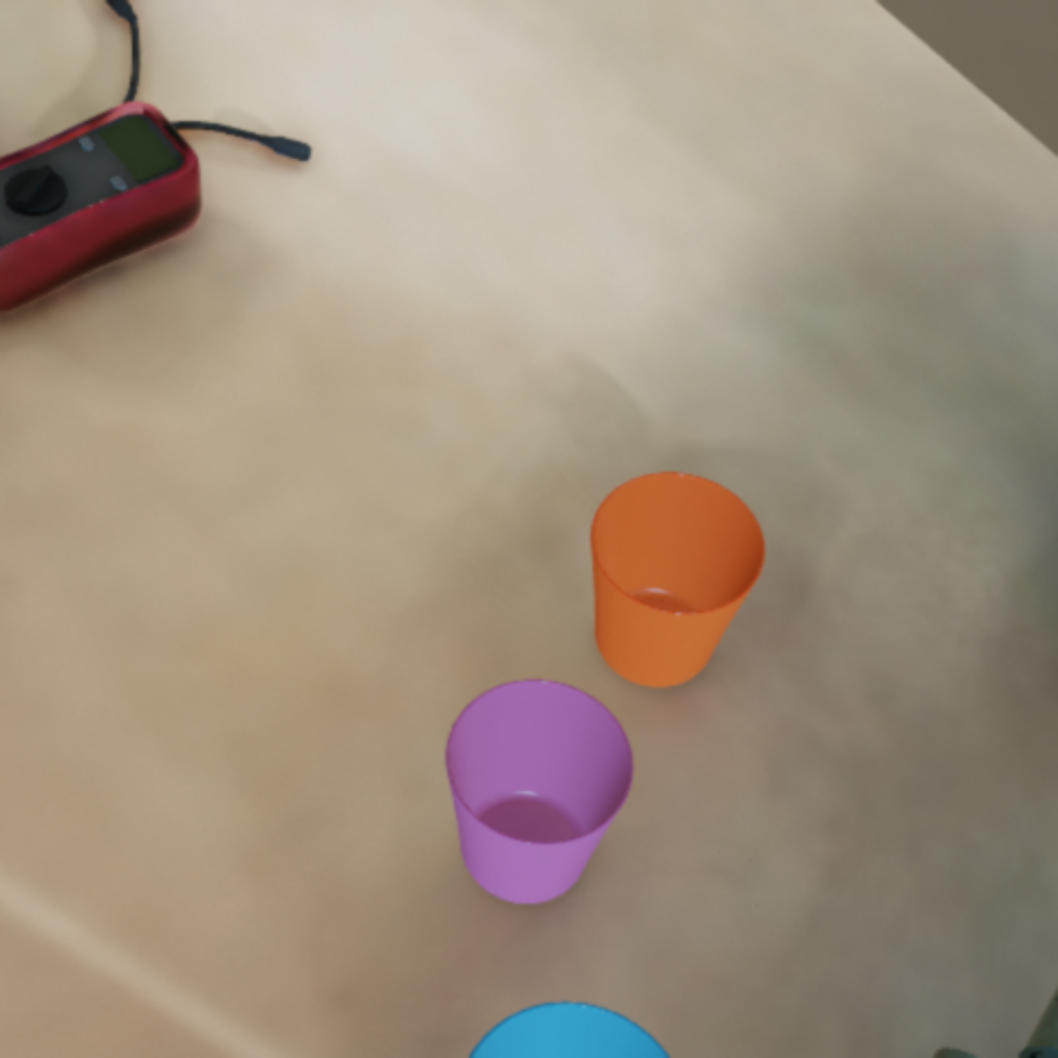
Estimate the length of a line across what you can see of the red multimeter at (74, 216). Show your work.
True span ≈ 7.6 cm
Edge pixels: (40, 141), (98, 268)
Span in the image = √((98 − 40)² + (268 − 141)²) = 140 px
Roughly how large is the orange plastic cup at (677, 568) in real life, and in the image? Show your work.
True span ≈ 10.2 cm
Edge pixels: (677, 471), (677, 685)
Span in the image = 685 − 471 = 214 px
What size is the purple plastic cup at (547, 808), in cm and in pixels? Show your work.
True span ≈ 9.6 cm
Edge pixels: (524, 679), (563, 892)
Span in the image = √((563 − 524)² + (892 − 679)²) = 217 px
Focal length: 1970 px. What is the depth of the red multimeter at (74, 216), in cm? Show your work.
Distance = focal length × true span / span in the image = 1970 × 7.6 / 140 = 106.9 cm
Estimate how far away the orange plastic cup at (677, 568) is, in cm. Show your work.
Distance = focal length × true span / span in the image = 1970 × 10.2 / 214 = 93.9 cm
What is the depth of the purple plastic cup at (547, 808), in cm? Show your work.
Distance = focal length × true span / span in the image = 1970 × 9.6 / 217 = 87.2 cm
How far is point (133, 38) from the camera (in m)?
1.192
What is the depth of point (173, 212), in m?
1.077
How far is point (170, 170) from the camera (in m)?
1.069
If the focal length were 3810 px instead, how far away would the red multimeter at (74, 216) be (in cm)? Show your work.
Distance = focal length × true span / span in the image = 3810 × 7.6 / 140 = 206.8 cm
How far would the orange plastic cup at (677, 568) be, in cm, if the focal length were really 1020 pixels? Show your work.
Distance = focal length × true span / span in the image = 1020 × 10.2 / 214 = 48.6 cm
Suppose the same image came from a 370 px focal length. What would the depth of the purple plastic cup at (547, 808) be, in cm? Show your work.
Distance = focal length × true span / span in the image = 370 × 9.6 / 217 = 16.4 cm
